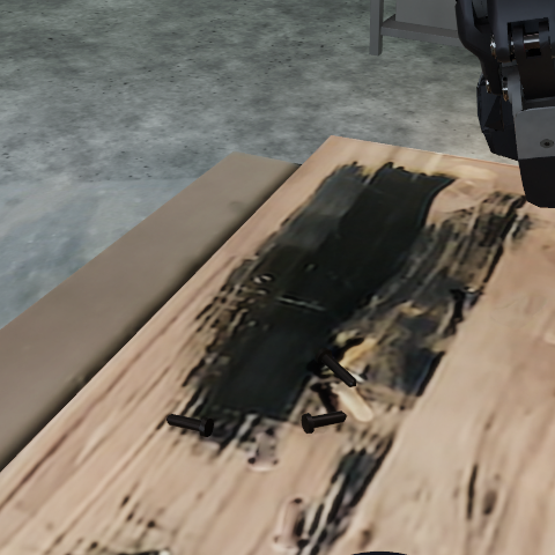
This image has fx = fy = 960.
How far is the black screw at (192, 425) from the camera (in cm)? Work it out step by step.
Physical span: about 1.5 cm
Opposite edges: (167, 423), (213, 427)
Apparent span = sqrt((213 - 167)^2 + (427 - 423)^2) = 46 px
Depth = focal length * physical span / apparent span = 960 * 1.5 / 46 = 31.3 cm
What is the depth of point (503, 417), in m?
0.305
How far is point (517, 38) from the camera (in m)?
0.288
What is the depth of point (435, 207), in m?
0.421
